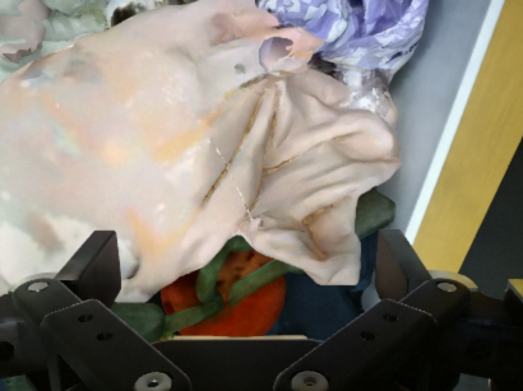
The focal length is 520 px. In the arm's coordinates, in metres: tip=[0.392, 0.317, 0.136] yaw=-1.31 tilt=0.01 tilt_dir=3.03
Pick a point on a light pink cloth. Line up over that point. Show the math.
Light pink cloth: pixel (172, 152)
Where the gripper would land: (252, 190)
Gap right in the image ≈ -0.036 m
Gap up in the image ≈ 0.019 m
Image right, in the arm's axes = (cos(yaw), sin(yaw)) = (cos(-1.31), sin(-1.31)) = (0.258, -0.966)
Image up, in the arm's axes = (-sin(yaw), cos(yaw)) = (0.966, 0.258)
Move = gap right · image right + gap up · image up = -0.036 · (0.258, -0.966) + 0.019 · (0.966, 0.258) = (0.009, 0.040) m
Goal = tip + move = (0.392, 0.317) + (0.009, 0.040) = (0.401, 0.357) m
Length of the move = √(0.009² + 0.040²) = 0.041 m
Lined up already (within 0.02 m)? 0.041 ≥ 0.02, so no
